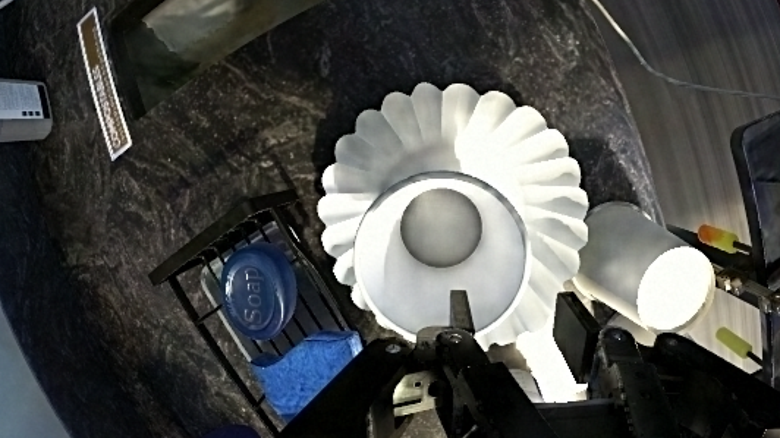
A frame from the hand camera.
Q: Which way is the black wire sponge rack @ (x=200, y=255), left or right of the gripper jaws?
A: left
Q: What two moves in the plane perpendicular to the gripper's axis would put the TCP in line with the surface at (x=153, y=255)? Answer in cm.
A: left 30.4 cm; down 3.2 cm
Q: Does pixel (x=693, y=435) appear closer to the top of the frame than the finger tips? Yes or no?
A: no
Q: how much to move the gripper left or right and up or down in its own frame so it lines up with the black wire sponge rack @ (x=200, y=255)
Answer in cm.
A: left 22.0 cm; down 2.0 cm
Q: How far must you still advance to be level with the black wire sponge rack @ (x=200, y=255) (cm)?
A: 13.9 cm
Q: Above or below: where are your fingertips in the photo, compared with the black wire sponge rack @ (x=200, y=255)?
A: below
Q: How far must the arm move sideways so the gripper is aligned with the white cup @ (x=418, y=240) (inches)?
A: left 1.6 in
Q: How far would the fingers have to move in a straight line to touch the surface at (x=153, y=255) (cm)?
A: 35.4 cm
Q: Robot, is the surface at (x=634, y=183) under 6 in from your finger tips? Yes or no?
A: no
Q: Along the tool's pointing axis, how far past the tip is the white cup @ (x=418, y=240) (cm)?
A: 13.9 cm
